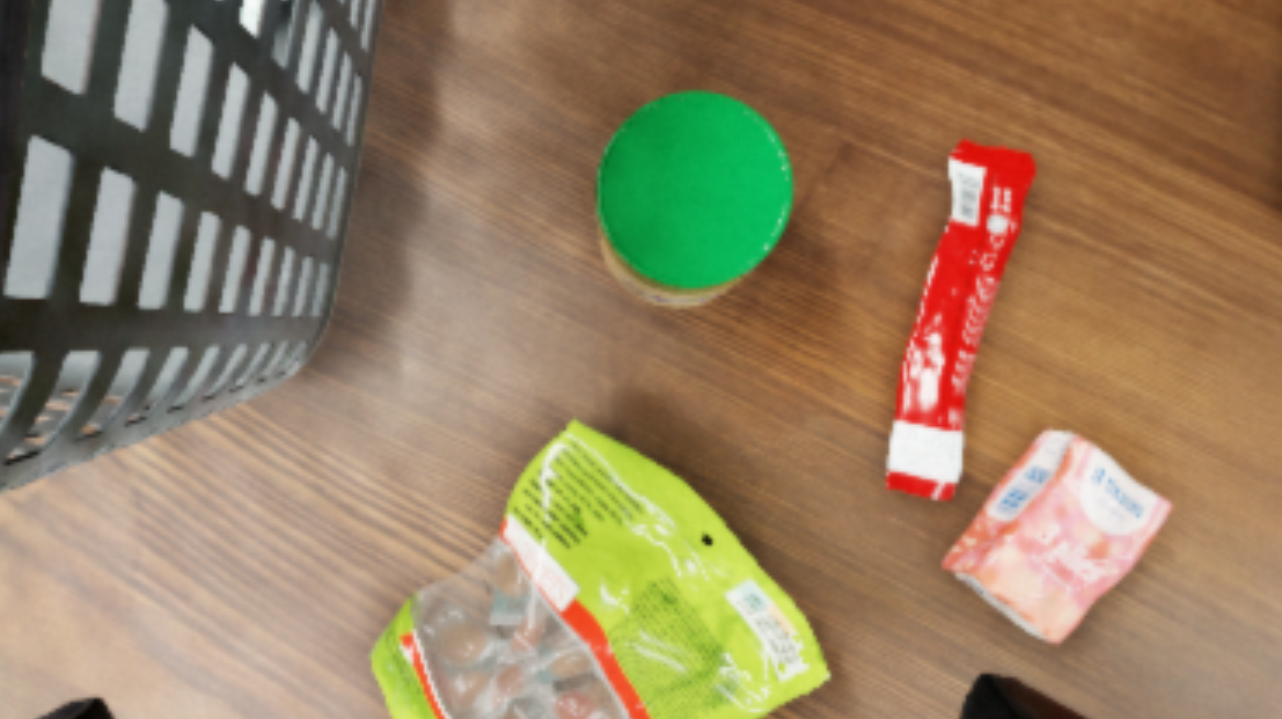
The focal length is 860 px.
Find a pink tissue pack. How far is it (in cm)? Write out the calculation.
Pixel: (1064, 540)
Opposite edges: (1001, 611), (1112, 462)
Size in the image = √((1112 - 1001)² + (611 - 462)²) = 186 px
True size ≈ 7.2 cm
Distance = focal length × true size / size in the image = 860 × 7.2 / 186 = 33.3 cm
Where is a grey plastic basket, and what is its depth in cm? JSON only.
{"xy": [57, 126], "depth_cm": 14.3}
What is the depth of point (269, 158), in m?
0.24
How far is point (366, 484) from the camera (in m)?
0.38
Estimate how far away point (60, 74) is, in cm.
36.0
